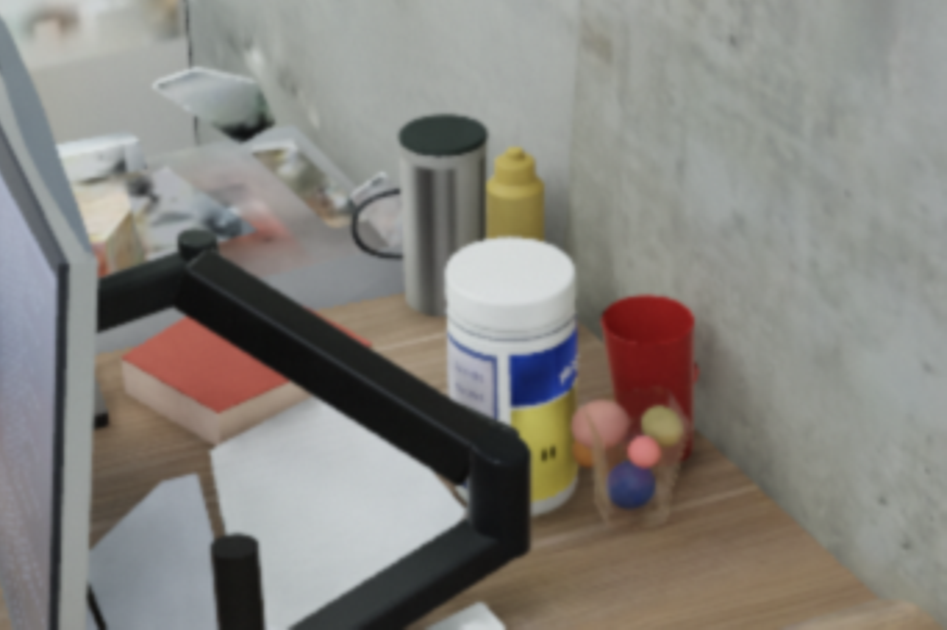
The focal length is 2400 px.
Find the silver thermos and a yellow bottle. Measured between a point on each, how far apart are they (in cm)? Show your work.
Silver thermos: at (440, 148), depth ≈ 231.0 cm
Yellow bottle: at (504, 217), depth ≈ 228.2 cm
Gap in the image plane ≈ 8.9 cm
Depth gap = 231.0 - 228.2 = 2.8 cm
Total distance = sqrt(gap in the image plane^2 + depth gap^2) = sqrt(8.9^2 + 2.8^2) = 9.3 cm
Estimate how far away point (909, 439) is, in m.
1.86
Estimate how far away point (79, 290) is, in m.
1.52
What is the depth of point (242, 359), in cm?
226.0
